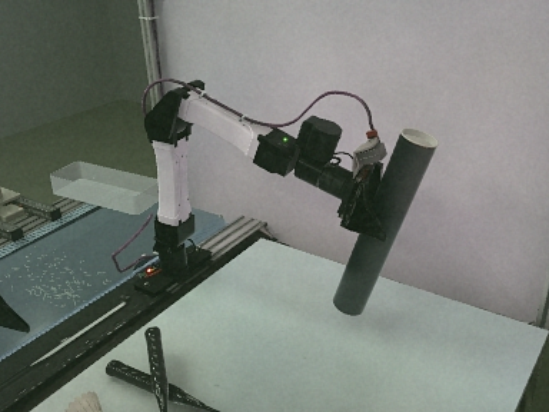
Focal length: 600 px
> Please determine how far apart the point at column 366, row 238 and the clear box seen at column 126, row 190 are.
Just about 37.5 inches.
> Work out how far the black badminton racket seen at column 126, row 376 is from the camera's viewpoint.
The depth is 42.8 inches.
> Of the clear box seen at column 126, row 190 and the dark grey tube seen at column 392, row 195, which one is farther from the camera?
That would be the clear box.
> Looking at this photo, what's the depth of the point at column 235, row 279?
54.8 inches or so.
> Straight-line distance, the dark grey tube seen at column 392, row 195 to the point at column 133, row 368?
Best guess: 22.2 inches.
> I'm wondering how far the black badminton racket seen at column 126, row 376 is from the point at column 416, row 168.
It comes to 25.0 inches.
> the point at column 170, row 118 or the point at column 416, row 168 nearer to camera
Closer: the point at column 416, row 168
